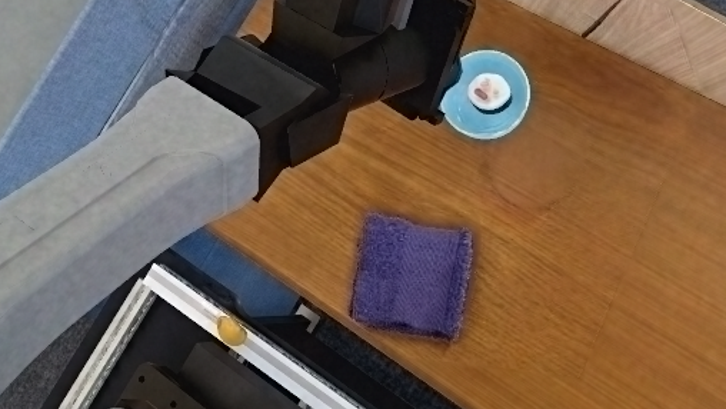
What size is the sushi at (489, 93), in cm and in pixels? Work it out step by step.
Physical span ≈ 3.6 cm
Edges: (477, 76), (501, 111)
Apparent span = √((501 − 477)² + (111 − 76)²) = 42 px
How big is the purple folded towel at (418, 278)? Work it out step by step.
Physical span ≈ 10.6 cm
Edges: (357, 267), (468, 287)
Apparent span = √((468 − 357)² + (287 − 267)²) = 113 px
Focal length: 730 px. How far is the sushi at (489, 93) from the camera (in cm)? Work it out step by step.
Distance = focal length × physical span / apparent span = 730 × 3.6 / 42 = 62.6 cm
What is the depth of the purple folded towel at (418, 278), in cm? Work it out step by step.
Distance = focal length × physical span / apparent span = 730 × 10.6 / 113 = 68.5 cm
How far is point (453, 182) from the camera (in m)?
0.693
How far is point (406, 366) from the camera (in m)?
0.675
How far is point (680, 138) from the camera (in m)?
0.651
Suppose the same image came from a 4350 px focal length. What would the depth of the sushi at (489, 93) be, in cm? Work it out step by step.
Distance = focal length × physical span / apparent span = 4350 × 3.6 / 42 = 372.9 cm
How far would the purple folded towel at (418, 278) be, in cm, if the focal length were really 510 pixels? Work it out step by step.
Distance = focal length × physical span / apparent span = 510 × 10.6 / 113 = 47.8 cm
